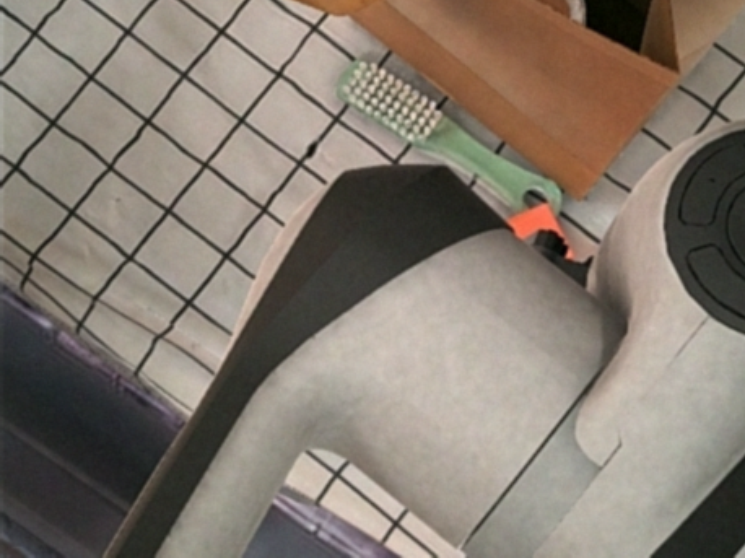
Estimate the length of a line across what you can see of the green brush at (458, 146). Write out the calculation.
Physical size ≈ 16.8 cm
Edges: (342, 71), (559, 212)
Apparent size = √((559 - 342)² + (212 - 71)²) = 259 px
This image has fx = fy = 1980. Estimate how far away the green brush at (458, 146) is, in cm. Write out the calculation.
Depth = focal length · physical size / apparent size = 1980 · 16.8 / 259 = 128.4 cm
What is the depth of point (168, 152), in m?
1.285
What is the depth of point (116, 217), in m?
1.274
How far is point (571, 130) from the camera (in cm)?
118.2
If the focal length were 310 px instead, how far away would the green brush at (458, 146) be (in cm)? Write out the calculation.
Depth = focal length · physical size / apparent size = 310 · 16.8 / 259 = 20.1 cm
